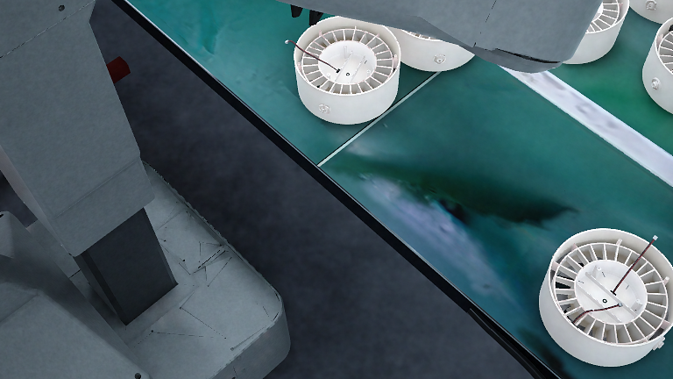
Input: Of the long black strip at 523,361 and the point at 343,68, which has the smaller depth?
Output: the long black strip at 523,361
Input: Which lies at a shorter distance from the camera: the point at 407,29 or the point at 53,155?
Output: the point at 407,29
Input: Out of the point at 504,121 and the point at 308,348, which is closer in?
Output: the point at 504,121
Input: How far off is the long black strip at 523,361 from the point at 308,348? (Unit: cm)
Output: 85.5 cm
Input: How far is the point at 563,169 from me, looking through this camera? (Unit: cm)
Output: 102.7 cm
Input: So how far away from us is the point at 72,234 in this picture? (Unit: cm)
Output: 115.7 cm
